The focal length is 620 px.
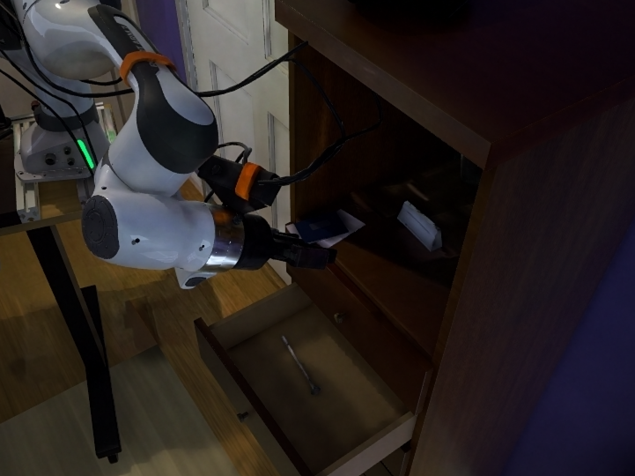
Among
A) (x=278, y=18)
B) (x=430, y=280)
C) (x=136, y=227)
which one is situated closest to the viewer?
(x=136, y=227)

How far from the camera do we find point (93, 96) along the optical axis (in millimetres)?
786

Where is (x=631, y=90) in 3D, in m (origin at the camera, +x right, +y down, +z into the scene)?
(0.342, -0.160, 0.671)

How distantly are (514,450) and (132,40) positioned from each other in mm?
1302

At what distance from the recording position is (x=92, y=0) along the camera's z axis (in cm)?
82.0

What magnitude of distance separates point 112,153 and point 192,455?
4.629 feet

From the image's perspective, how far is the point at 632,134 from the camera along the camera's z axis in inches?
29.61

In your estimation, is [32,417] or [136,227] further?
[32,417]

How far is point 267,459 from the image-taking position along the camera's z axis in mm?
1892

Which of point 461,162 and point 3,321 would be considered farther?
point 3,321

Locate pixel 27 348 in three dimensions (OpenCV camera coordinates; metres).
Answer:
(-1.013, 0.386, 2.159)

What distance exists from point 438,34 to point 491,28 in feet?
0.22

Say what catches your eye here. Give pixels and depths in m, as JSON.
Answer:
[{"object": "white folded card", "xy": [411, 220], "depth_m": 1.020}, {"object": "small blue booklet", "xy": [333, 225], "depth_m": 1.028}]

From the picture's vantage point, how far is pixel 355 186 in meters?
1.09

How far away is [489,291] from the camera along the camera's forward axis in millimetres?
783

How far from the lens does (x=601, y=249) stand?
0.96 meters

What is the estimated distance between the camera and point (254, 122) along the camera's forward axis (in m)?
2.02

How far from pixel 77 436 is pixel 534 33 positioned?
179.4 centimetres
